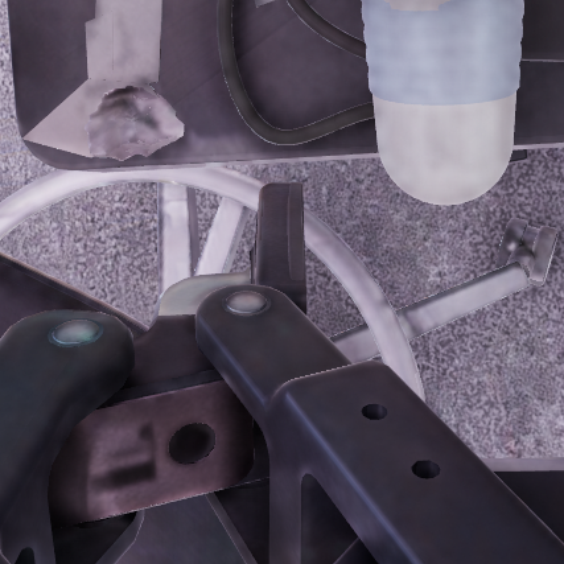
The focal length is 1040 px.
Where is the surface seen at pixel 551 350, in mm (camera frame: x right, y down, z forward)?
(285, 72, 1094)

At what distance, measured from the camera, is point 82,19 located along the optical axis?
1.032 ft

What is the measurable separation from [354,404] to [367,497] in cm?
1.2

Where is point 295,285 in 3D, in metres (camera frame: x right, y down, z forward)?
(0.002, 0.000, 0.130)

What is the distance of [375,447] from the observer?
9.1 cm

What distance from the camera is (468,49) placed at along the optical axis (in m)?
0.220

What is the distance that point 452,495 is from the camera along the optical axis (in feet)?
0.279

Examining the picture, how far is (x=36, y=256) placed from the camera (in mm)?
1252

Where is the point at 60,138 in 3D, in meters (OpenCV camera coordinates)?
(-0.067, -0.044, 0.319)

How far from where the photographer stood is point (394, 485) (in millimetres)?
86

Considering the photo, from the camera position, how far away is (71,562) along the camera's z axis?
117 mm

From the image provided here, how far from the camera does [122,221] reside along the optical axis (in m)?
1.217

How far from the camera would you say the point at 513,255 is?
1015mm
